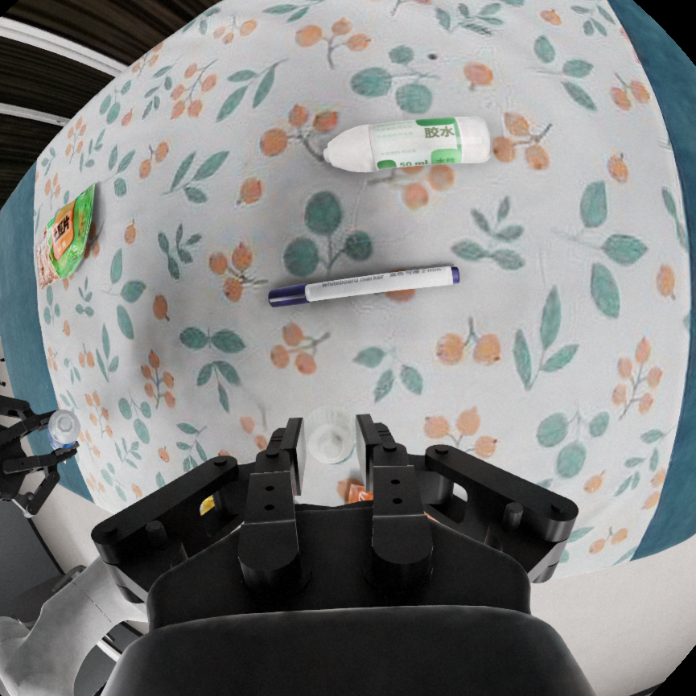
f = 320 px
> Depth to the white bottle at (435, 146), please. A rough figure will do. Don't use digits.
eighteen centimetres
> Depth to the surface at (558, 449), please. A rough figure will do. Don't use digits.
twenty-two centimetres
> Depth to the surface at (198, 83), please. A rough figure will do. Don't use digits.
twenty-three centimetres
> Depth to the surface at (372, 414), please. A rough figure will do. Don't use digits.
twenty-six centimetres
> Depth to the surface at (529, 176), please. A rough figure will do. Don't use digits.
nineteen centimetres
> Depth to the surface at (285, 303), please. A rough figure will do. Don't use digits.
twenty-four centimetres
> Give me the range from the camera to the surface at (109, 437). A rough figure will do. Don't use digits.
thirty-seven centimetres
